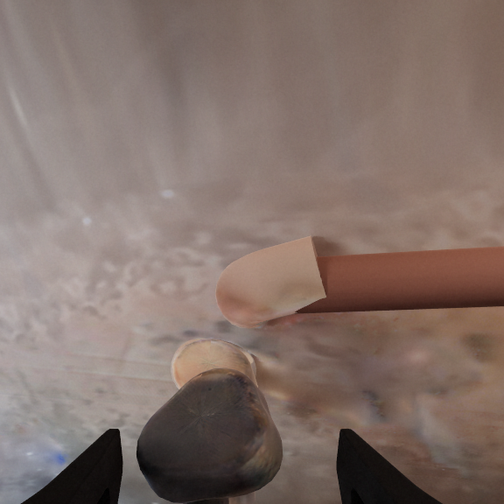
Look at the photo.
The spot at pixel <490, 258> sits 7.5 in from the camera.
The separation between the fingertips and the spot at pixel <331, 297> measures 3.5 in.
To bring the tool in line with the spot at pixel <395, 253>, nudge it right.
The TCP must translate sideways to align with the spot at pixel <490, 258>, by 4.1 in to the right.
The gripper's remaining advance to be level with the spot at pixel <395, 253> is 3.4 in.
